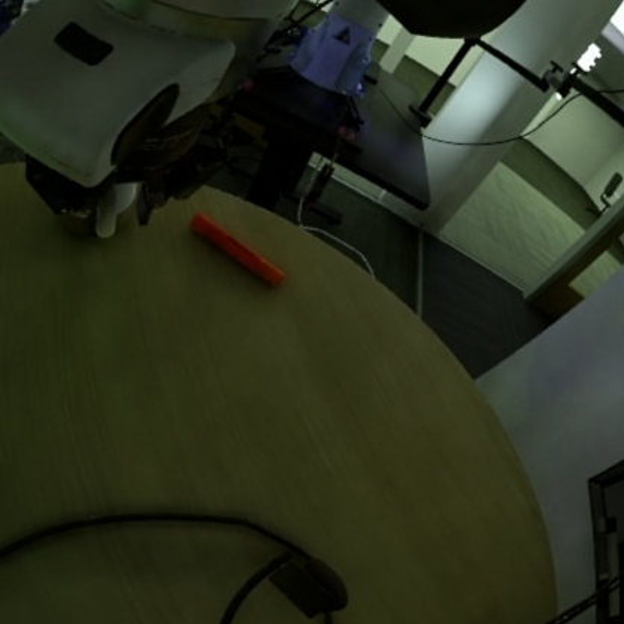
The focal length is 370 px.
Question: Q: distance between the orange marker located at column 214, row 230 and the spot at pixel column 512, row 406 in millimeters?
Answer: 753 mm.

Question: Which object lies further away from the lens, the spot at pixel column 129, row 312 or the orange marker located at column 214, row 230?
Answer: The orange marker located at column 214, row 230.

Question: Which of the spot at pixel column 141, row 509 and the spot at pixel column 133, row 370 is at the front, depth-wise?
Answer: The spot at pixel column 141, row 509.

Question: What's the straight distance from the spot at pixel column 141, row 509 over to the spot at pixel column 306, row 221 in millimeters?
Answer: 1576 mm.

